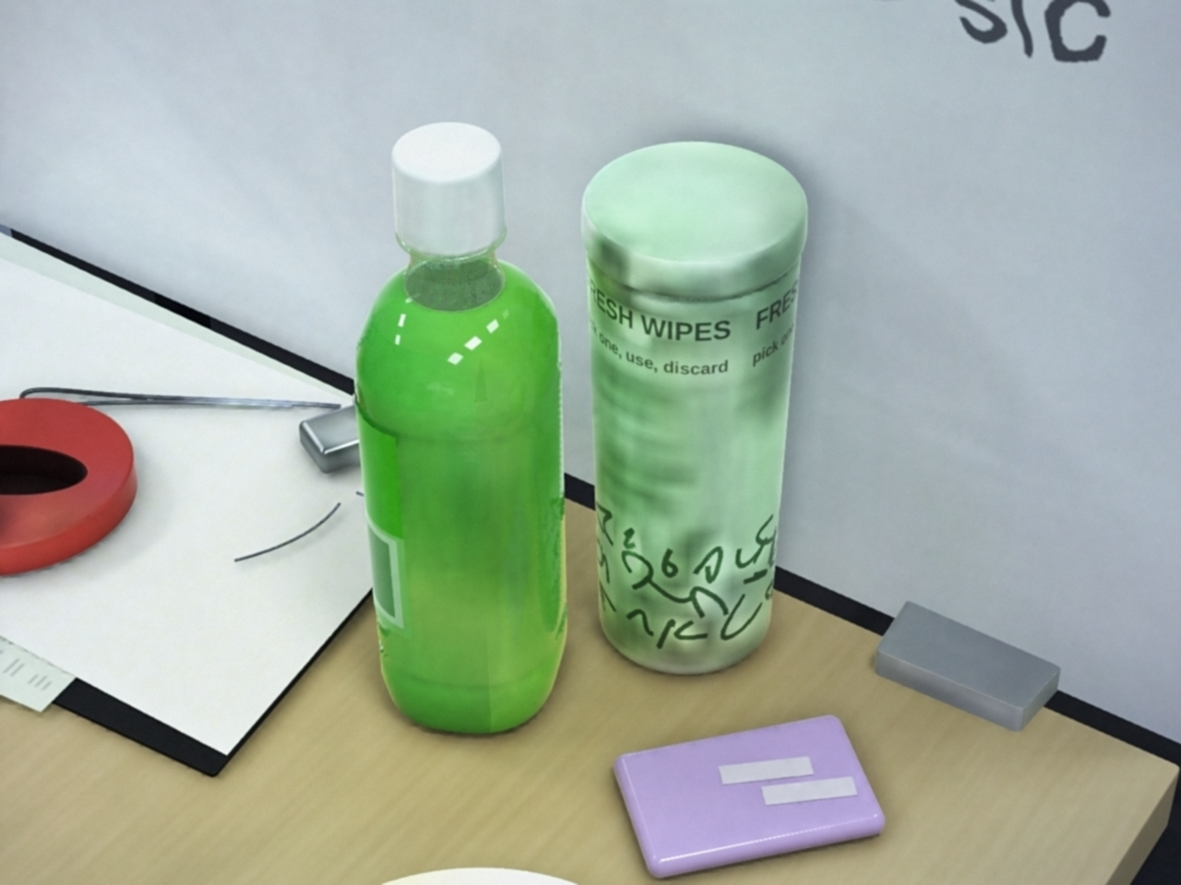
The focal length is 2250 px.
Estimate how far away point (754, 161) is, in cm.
70.2
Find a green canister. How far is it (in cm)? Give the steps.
Location: (676, 430)
Opposite edges: (592, 407), (787, 407)
Apparent size = 787 - 592 = 195 px
Real size: about 6.3 cm
Distance from the camera = focal length * real size / apparent size = 2250 * 6.3 / 195 = 72.7 cm
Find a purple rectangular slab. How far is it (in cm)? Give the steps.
Location: (803, 796)
Opposite edges: (630, 818), (863, 771)
Apparent size = sqrt((863 - 630)^2 + (818 - 771)^2) = 238 px
Real size: about 7.8 cm
Distance from the camera = focal length * real size / apparent size = 2250 * 7.8 / 238 = 73.7 cm
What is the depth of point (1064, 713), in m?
1.83
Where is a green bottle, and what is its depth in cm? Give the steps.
Location: (461, 654)
Opposite edges: (358, 430), (562, 425)
Apparent size = sqrt((562 - 358)^2 + (430 - 425)^2) = 204 px
Real size: about 6.5 cm
Distance from the camera = focal length * real size / apparent size = 2250 * 6.5 / 204 = 71.7 cm
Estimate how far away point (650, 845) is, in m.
0.70
